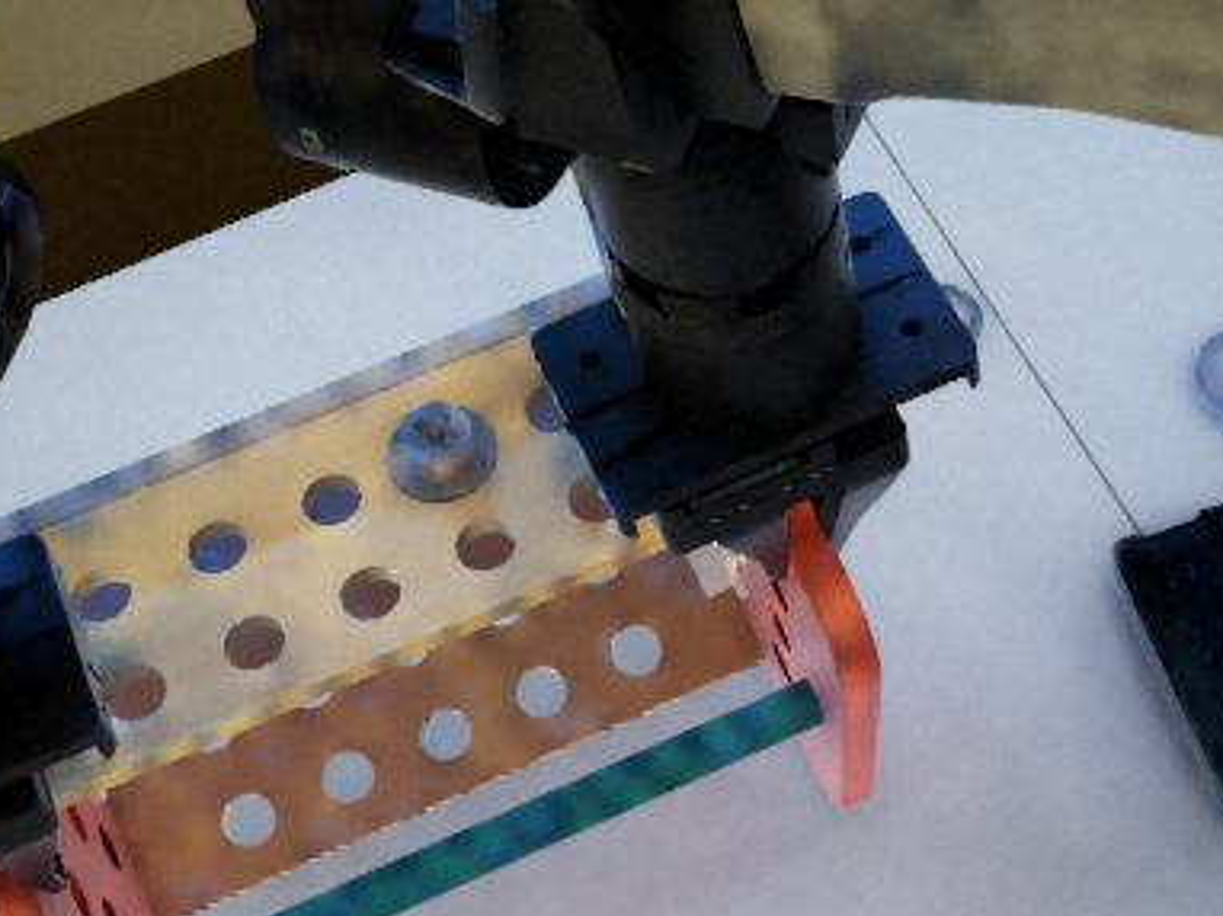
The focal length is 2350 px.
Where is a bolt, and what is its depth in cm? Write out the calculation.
Position in the image: (462, 459)
Edges: (387, 442), (495, 466)
Apparent span = sqrt((495 - 387)^2 + (466 - 442)^2) = 111 px
Physical span: about 3.4 cm
Distance = focal length * physical span / apparent span = 2350 * 3.4 / 111 = 72.0 cm
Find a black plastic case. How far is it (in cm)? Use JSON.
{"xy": [1208, 613], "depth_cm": 85.2}
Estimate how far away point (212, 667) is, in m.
0.654
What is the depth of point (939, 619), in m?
0.859
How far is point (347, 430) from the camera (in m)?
0.691
